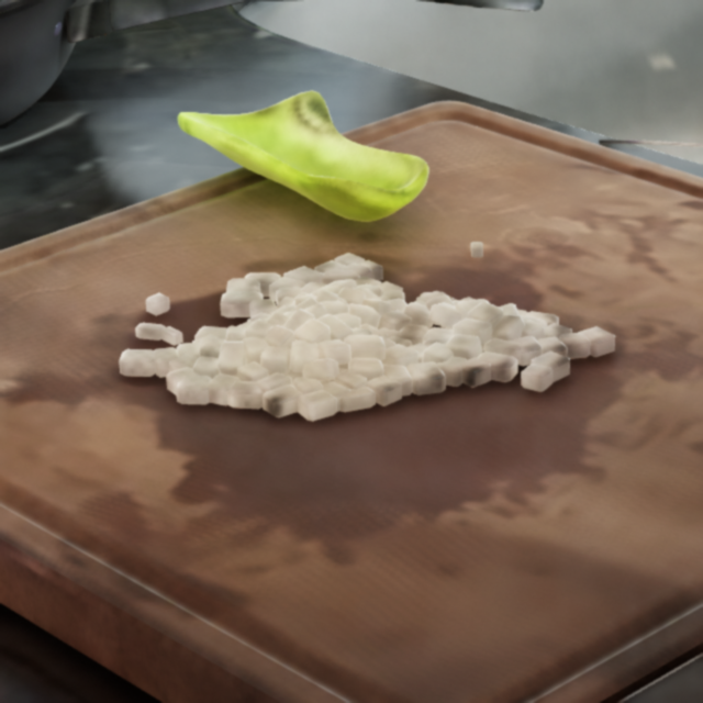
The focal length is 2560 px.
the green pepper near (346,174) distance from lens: 644 millimetres.
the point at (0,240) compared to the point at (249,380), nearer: The point at (249,380).
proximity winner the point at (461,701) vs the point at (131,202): The point at (461,701).
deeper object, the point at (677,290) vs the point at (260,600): The point at (677,290).
